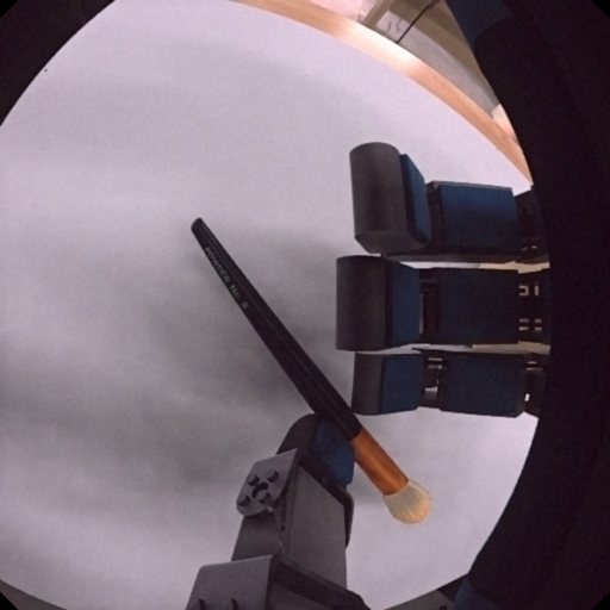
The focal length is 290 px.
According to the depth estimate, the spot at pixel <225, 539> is 11.9 cm from the camera.
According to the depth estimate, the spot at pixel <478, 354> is 10.0 cm from the camera.
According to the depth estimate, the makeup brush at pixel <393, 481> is 11.2 cm from the camera.
